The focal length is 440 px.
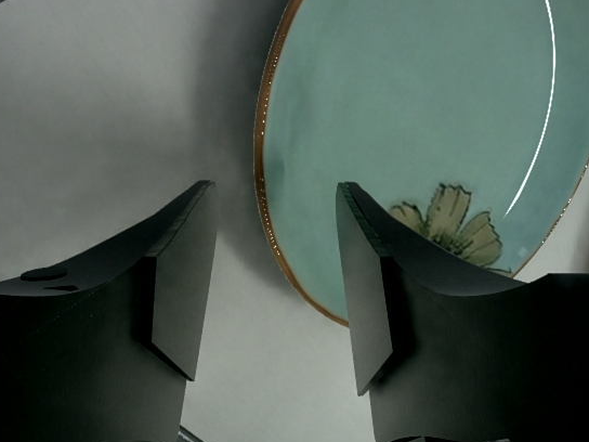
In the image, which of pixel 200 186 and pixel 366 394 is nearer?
pixel 200 186

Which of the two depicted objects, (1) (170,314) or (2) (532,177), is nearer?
(1) (170,314)

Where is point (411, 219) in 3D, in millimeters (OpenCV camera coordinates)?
(58, -1, 217)

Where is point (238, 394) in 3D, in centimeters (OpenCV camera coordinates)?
(-2.7, 8.5, 21.6)

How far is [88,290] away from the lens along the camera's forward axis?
64mm

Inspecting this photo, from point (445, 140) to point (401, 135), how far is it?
0.028 m

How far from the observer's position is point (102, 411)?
0.071 meters

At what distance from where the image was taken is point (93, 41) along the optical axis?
5.24 inches

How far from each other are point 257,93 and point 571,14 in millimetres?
159

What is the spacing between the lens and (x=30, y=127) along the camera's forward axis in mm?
134

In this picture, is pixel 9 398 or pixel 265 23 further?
pixel 265 23

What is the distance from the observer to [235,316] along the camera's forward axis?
19.7 centimetres

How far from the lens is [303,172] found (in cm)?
17.3

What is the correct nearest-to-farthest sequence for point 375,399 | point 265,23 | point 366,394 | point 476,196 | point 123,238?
point 123,238
point 375,399
point 265,23
point 476,196
point 366,394

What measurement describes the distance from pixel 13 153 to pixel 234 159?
2.81 inches

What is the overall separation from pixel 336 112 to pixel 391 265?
103 millimetres

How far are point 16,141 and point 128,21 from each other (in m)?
0.050

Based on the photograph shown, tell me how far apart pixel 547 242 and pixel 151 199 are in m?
0.269

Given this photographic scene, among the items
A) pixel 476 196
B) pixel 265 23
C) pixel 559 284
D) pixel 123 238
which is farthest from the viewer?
pixel 476 196

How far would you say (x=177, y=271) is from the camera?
0.335 feet

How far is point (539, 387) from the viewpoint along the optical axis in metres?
0.036

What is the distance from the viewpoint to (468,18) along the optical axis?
0.188 m

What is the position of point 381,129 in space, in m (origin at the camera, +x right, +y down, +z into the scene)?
(0.037, -0.039, 0.188)
